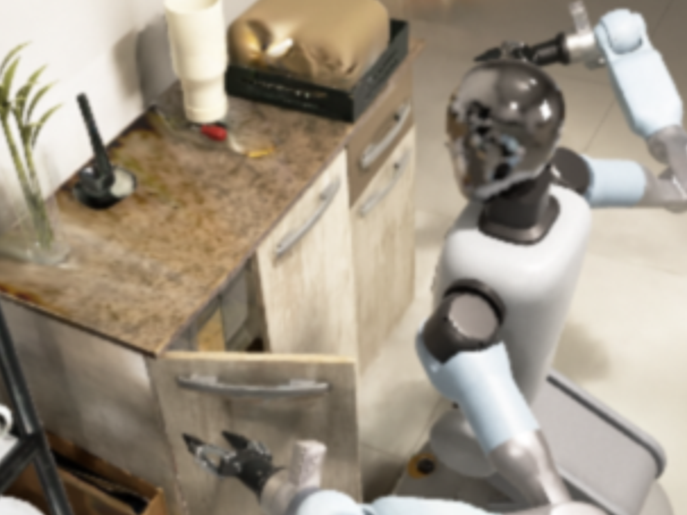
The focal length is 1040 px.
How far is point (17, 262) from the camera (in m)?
1.827
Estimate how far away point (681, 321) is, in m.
2.839
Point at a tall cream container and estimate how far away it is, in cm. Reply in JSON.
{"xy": [205, 82], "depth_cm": 201.5}
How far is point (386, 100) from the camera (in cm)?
217.1
